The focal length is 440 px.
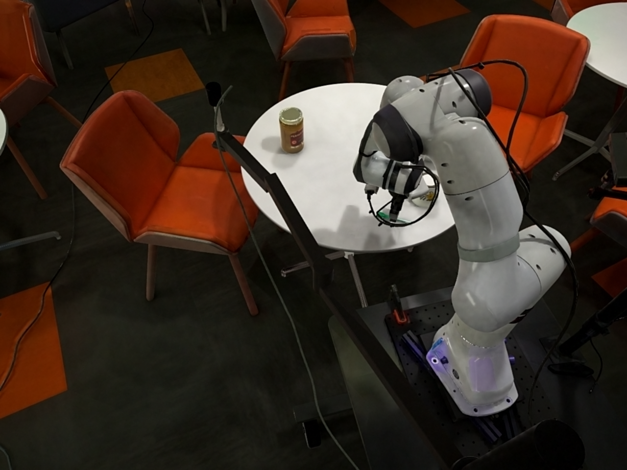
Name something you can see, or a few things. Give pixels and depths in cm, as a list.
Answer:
- orange chair (191, 211): 187.1 cm
- peanut butter jar (289, 144): 163.2 cm

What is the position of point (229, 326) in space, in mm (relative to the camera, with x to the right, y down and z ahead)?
(-394, 431, 2056)

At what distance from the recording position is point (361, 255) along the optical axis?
229.4cm

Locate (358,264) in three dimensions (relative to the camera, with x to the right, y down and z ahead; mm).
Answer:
(232, 151, 2263)

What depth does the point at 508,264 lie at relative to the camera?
71.4cm

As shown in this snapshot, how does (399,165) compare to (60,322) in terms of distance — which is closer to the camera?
(399,165)

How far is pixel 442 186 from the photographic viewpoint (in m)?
0.745

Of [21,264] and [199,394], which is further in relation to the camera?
[21,264]

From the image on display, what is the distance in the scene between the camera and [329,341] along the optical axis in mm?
2007

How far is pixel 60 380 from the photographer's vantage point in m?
1.909

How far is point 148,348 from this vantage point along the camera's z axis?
1995 millimetres

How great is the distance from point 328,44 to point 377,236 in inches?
62.44

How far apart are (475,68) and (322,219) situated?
1.432 metres

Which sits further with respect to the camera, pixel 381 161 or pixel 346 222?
pixel 346 222

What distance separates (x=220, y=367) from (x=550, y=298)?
1602 mm

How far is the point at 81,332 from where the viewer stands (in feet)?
6.710

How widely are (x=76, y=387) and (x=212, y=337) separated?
60.3cm

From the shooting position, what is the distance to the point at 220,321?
207.2cm
